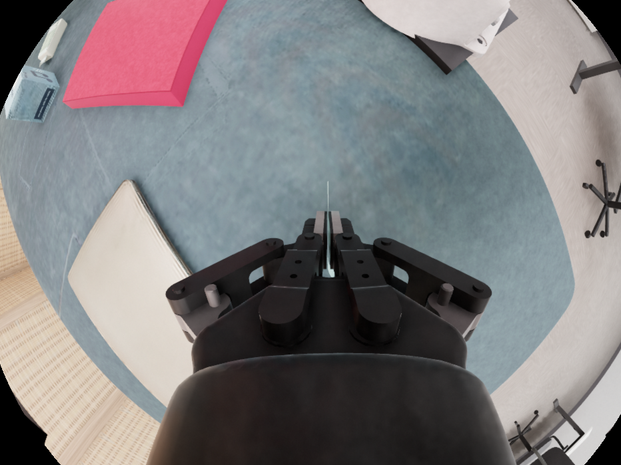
Q1. Tell me how much more distant the spot at (556, 165) is than the spot at (408, 401).
A1. 0.820 metres

Q2. Give the depth of the red rectangular slab at (140, 68) relative to the camera.
A2. 0.160 metres

Q3. Say whether the spot at (348, 325) sits closer to the lens than the spot at (107, 75) does. True or false?
A3. true

Q4. Distance, the spot at (408, 401) to the red rectangular slab at (140, 68)?
A4. 0.300 metres

Q5. From the spot at (348, 325), how far is the spot at (330, 241)?
A5. 0.064 metres

Q6. From where this photo was taken, how far away is the spot at (142, 48)?
A6. 0.155 metres

